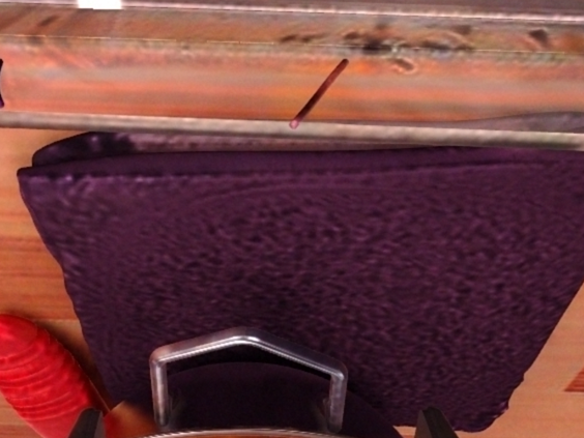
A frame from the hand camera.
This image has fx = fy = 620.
For the point at (x=90, y=250) and the point at (x=112, y=328), whose distance to the camera is larger?
The point at (x=112, y=328)
For the point at (x=51, y=213) and the spoon at (x=62, y=385), whose distance to the camera is larger?
The spoon at (x=62, y=385)
For the point at (x=196, y=137) and the point at (x=393, y=350), whose distance to the camera is larger?
The point at (x=393, y=350)
What's the length of the vector from the spoon at (x=62, y=385) to the point at (x=445, y=333)? Round it.
10 centimeters
I'm wondering how far the point at (x=112, y=328) is from the point at (x=51, y=213). Round it.
4 centimeters
Checking: how far is the point at (x=558, y=292) from the point at (x=90, y=250)? Round it.
10 centimeters
Find the distance between the point at (x=445, y=333) and the camera. Round it.
15 centimeters
